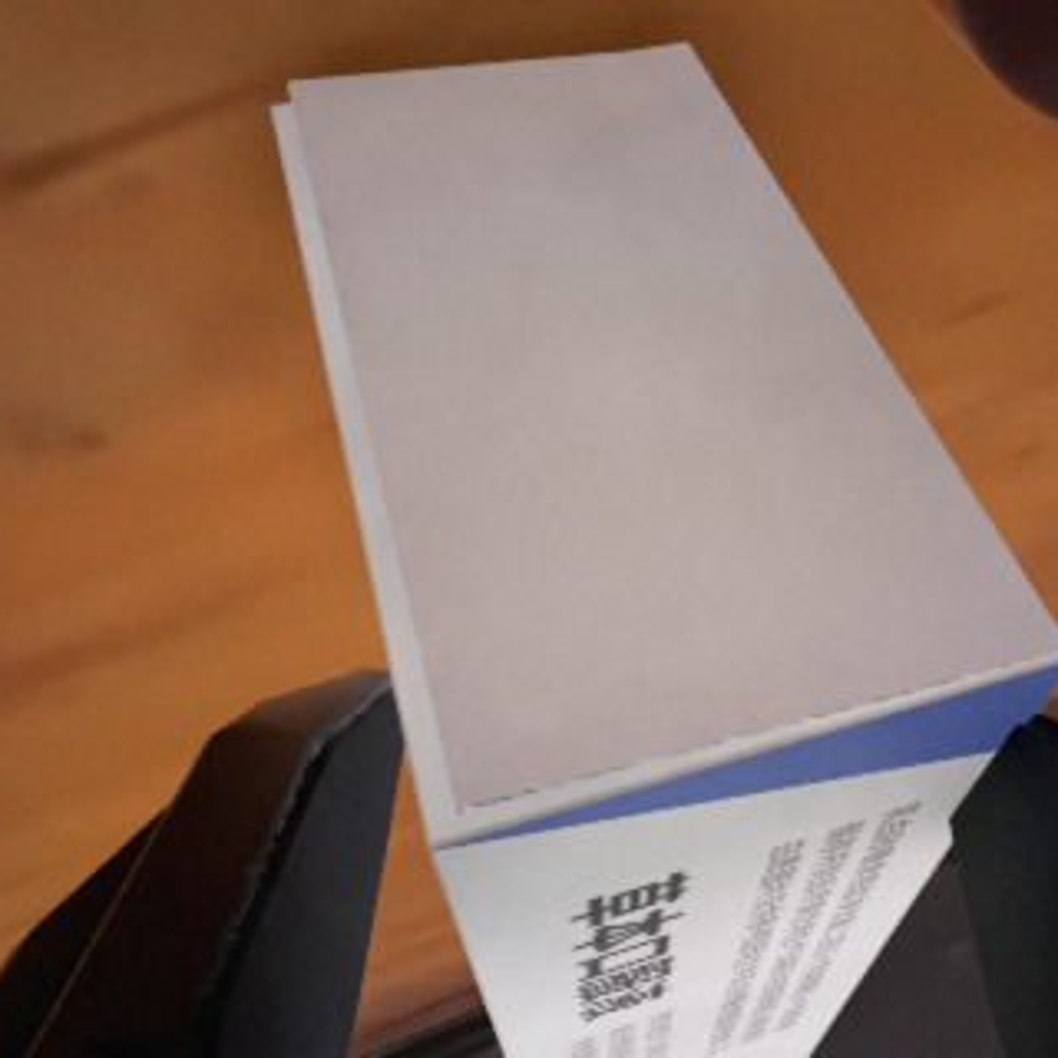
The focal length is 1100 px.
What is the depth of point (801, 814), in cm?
8.7
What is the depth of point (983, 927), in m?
0.092
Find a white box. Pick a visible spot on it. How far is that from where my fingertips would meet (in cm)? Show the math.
Where the fingertips would meet: at (683, 694), depth ≈ 10.9 cm
White box: at (702, 629), depth ≈ 7.8 cm
Ahead = object depth - fingertip depth = 7.8 - 10.9 = -3.1 cm
Right of the fingertips ≈ 0.0 cm
Down from the fingertips ≈ -0.9 cm
Straight-line distance = √(ahead² + right² + down²) = √((-3.1)² + 0.0² + (-0.9)²) = 3.2 cm
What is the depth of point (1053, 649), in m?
0.080
